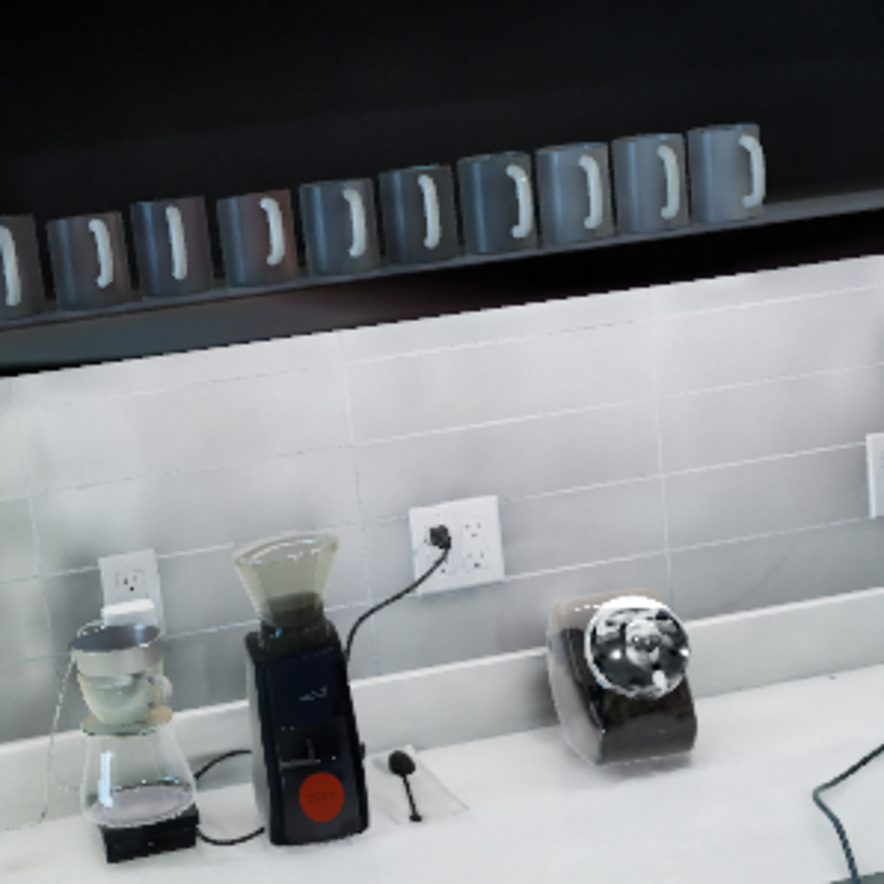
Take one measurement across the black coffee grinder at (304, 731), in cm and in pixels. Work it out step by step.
Real size ~ 33.9 cm
Opposite edges: (289, 558), (315, 845)
Size in the image = sqrt((315 - 289)**2 + (845 - 558)**2) = 288 px
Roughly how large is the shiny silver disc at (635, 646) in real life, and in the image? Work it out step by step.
Real size ~ 12.8 cm
Opposite edges: (589, 623), (684, 671)
Size in the image = sqrt((684 - 589)**2 + (671 - 623)**2) = 106 px
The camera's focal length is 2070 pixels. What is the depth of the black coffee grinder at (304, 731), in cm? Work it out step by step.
Distance = focal length * real size / size in the image = 2070 * 33.9 / 288 = 243.7 cm
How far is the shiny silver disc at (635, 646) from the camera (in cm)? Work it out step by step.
Distance = focal length * real size / size in the image = 2070 * 12.8 / 106 = 250.0 cm
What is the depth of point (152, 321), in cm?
214.7
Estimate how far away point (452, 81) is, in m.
2.498
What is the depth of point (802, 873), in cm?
220.6
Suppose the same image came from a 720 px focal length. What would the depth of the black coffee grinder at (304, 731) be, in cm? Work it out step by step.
Distance = focal length * real size / size in the image = 720 * 33.9 / 288 = 84.8 cm
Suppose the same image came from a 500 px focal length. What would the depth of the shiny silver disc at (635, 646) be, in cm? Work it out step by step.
Distance = focal length * real size / size in the image = 500 * 12.8 / 106 = 60.4 cm
